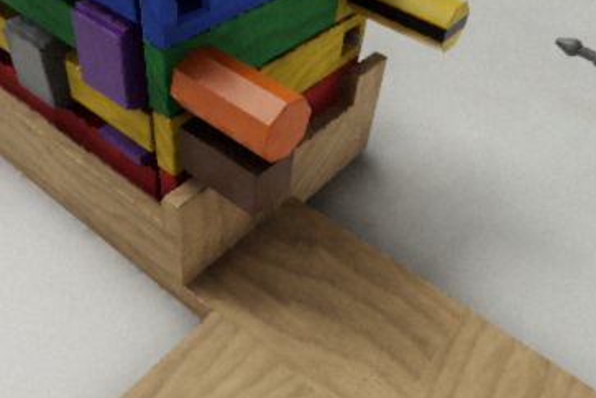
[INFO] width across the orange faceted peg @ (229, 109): 1.2 cm
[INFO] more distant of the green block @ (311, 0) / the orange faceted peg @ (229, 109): the green block
